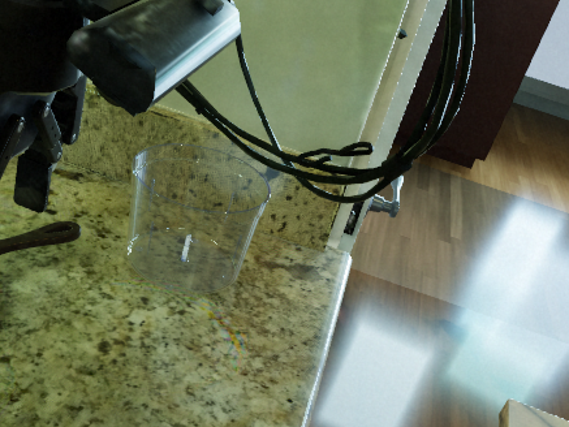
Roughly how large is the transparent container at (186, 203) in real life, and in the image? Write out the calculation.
Physical size: about 12.1 cm
Edge pixels: (130, 199), (251, 239)
Size in pixels = sqrt((251 - 130)^2 + (239 - 199)^2) = 127 px
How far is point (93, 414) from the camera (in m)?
0.53
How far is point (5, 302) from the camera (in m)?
0.61
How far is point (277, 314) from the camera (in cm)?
69.4
